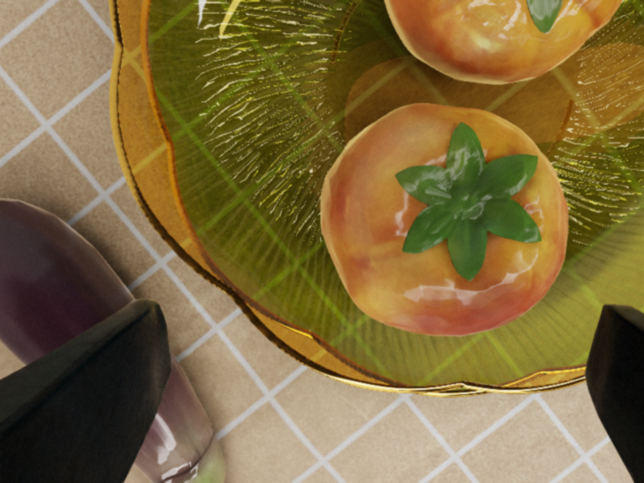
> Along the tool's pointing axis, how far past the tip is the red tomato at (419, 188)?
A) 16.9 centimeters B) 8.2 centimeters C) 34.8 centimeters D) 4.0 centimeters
D
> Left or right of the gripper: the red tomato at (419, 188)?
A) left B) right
B
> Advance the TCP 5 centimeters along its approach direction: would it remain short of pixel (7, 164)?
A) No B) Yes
B
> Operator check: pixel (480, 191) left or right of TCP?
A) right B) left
A
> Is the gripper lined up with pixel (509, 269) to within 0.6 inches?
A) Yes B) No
B
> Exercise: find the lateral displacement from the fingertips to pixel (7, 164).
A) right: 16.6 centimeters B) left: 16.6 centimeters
B
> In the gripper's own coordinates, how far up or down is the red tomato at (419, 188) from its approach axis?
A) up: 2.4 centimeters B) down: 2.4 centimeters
A
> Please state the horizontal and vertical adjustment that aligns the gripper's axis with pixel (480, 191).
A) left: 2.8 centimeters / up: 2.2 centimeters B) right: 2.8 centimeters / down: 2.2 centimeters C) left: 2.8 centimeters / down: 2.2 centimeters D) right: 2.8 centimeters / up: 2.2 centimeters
D
